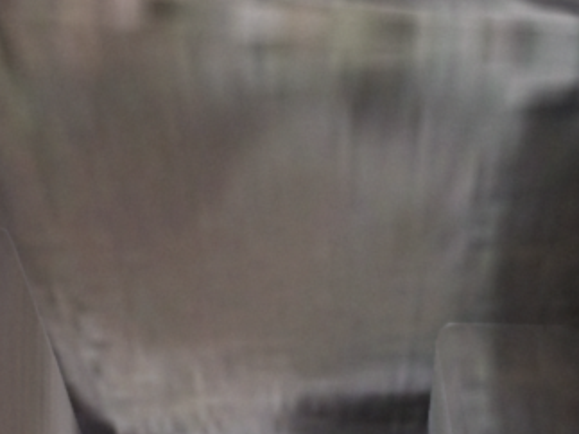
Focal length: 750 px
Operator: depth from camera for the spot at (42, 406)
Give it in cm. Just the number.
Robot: 6.7
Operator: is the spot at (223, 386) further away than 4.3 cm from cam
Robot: Yep
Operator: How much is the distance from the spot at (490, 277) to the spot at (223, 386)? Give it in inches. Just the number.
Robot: 1.1
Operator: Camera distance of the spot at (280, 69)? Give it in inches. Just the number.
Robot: 2.0
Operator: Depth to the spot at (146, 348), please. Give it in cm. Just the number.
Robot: 7.1
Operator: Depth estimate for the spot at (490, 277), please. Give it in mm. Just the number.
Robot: 63
